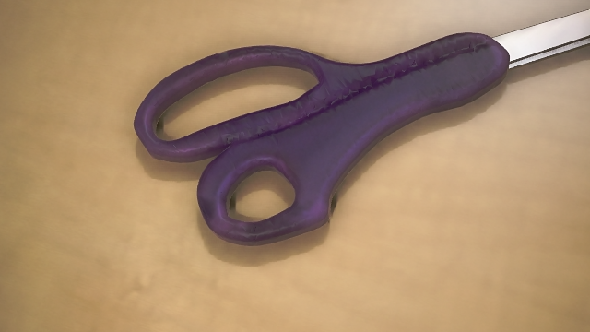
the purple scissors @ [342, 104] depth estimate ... 339 mm
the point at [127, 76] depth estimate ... 364 mm
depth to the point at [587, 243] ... 323 mm
